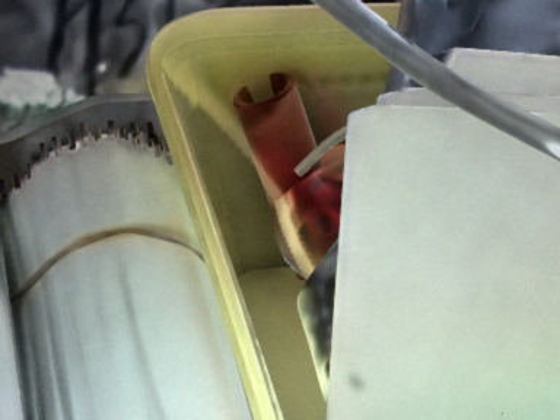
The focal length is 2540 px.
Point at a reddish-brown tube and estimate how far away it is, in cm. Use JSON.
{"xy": [271, 131], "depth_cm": 61.9}
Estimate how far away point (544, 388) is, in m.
0.531
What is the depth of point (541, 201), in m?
0.520
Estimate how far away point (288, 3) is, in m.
0.664
